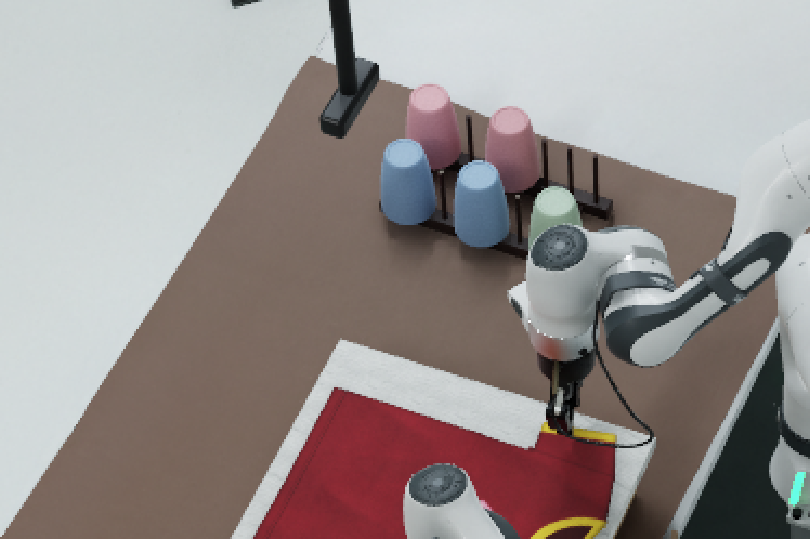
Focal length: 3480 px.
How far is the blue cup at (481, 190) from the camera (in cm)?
497.7
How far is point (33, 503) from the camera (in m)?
4.62
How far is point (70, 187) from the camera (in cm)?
491.1
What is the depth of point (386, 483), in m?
4.51
